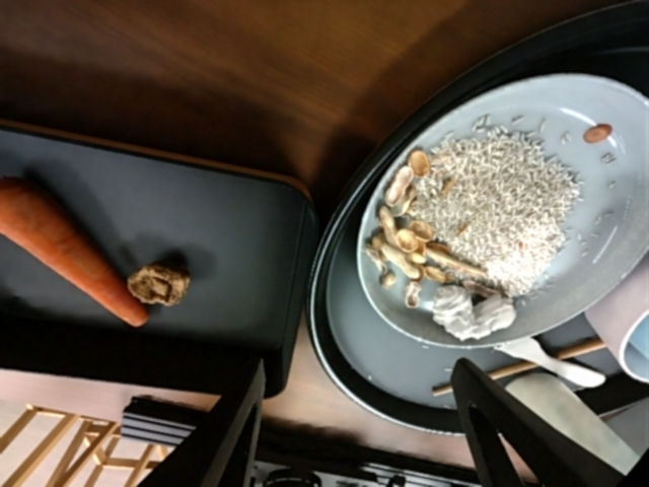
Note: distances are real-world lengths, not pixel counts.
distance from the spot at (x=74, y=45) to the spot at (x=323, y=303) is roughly 21.8 centimeters
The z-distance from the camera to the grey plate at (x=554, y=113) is 14.1 centimeters.
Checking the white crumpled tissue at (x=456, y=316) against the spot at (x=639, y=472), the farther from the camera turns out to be the white crumpled tissue at (x=456, y=316).
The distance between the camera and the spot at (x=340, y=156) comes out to 16.1 centimeters.
